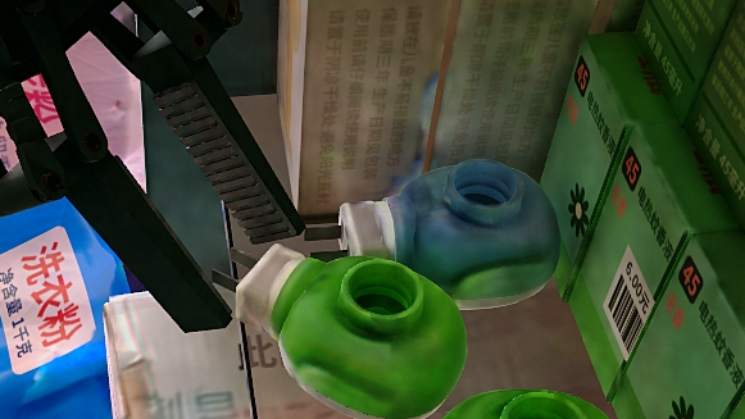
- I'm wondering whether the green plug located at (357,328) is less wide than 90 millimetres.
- yes
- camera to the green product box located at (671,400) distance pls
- around 335 millimetres
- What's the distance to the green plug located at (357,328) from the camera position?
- around 352 millimetres
